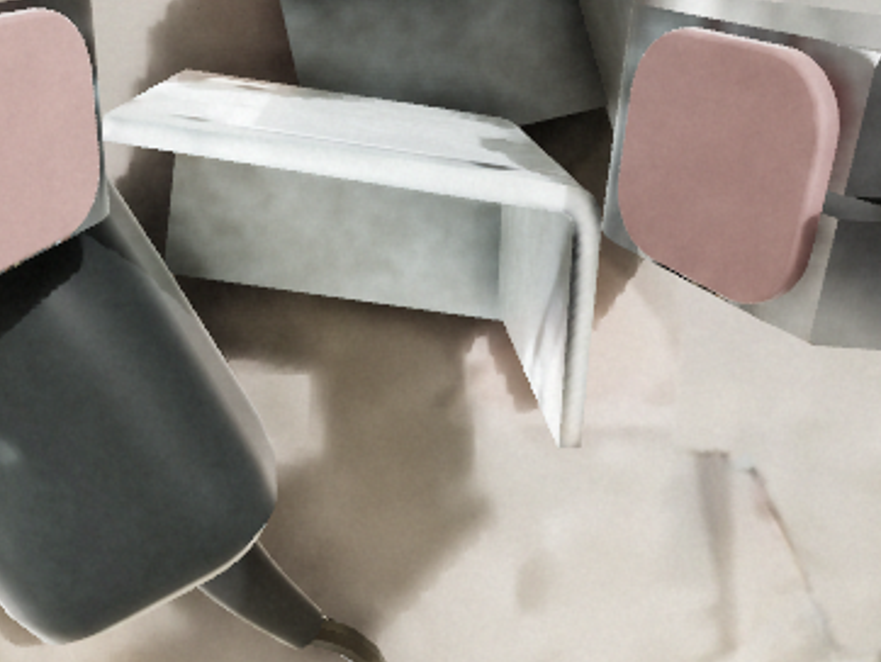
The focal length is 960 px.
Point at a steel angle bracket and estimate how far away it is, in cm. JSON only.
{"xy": [356, 222], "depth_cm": 20.7}
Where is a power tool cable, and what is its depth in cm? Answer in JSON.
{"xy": [354, 646], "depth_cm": 21.7}
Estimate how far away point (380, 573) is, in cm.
22.9
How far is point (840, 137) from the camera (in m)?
0.10
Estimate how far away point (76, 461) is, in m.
0.17
